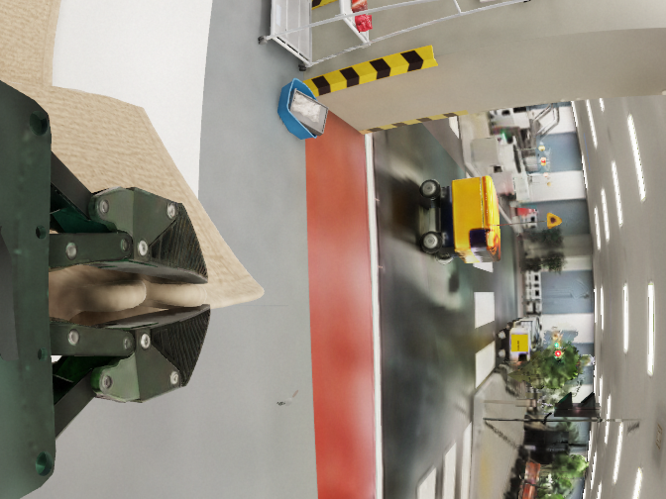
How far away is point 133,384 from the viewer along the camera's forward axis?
121mm

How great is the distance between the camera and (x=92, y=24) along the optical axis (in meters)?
0.46

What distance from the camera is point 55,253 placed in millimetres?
92

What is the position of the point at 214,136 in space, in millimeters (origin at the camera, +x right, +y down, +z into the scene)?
(-507, -496, 1768)

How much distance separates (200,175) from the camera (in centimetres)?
168.1

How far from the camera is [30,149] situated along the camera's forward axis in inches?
2.74

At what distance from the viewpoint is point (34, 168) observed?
71 millimetres

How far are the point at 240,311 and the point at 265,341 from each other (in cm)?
21.8

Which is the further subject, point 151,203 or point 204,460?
point 204,460

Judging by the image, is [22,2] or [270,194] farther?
[270,194]

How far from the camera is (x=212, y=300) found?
0.767ft

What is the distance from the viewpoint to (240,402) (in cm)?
173.8

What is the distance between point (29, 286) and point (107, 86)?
20.82 inches

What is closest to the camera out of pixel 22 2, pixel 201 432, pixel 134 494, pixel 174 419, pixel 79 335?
pixel 79 335

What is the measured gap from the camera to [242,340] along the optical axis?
5.913 feet

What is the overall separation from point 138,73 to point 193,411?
52.35 inches

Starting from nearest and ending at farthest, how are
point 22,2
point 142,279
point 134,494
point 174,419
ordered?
point 142,279, point 22,2, point 134,494, point 174,419

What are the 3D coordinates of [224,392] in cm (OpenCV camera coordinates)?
(-45.2, 58.4, 166.4)

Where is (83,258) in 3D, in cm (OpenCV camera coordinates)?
(-6.8, 0.1, 10.3)

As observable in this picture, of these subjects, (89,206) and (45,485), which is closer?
(89,206)

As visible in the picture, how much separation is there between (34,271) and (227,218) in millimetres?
1781

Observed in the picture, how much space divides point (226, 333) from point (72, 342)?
66.96 inches

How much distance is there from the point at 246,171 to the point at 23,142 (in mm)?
1930
